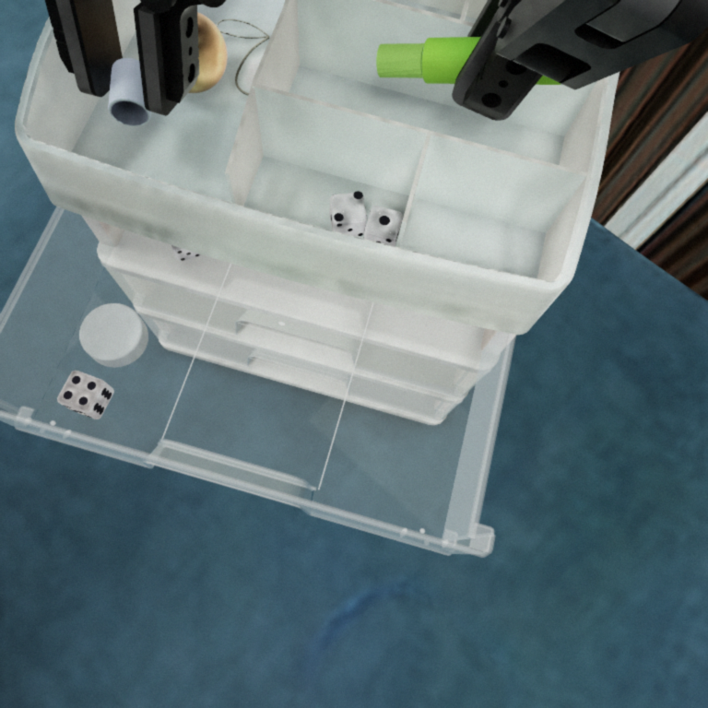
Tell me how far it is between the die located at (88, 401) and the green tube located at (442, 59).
0.197 m
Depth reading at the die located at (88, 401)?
0.258 m
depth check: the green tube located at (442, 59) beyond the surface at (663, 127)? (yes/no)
no
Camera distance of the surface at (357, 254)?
0.216 m
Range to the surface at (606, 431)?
0.423 m
